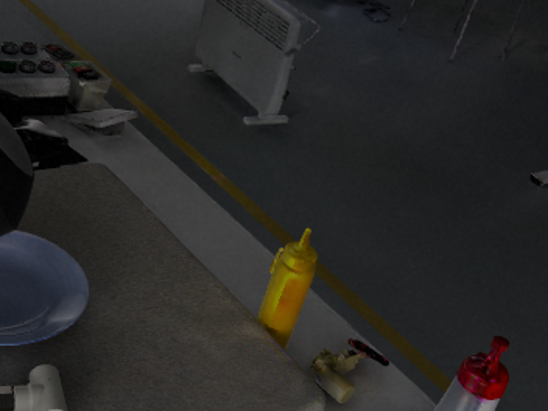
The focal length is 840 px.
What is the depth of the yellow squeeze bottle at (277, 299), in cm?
96.9
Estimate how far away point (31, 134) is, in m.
1.225
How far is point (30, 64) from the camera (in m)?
1.372
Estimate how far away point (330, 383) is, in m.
0.977
